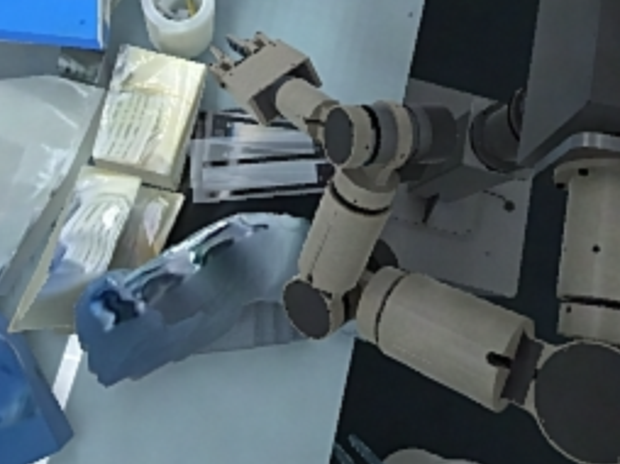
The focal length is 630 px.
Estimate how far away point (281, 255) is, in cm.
90.6
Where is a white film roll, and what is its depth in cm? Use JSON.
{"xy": [172, 40], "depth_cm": 100.0}
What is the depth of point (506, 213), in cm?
161.0
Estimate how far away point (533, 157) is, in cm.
82.2
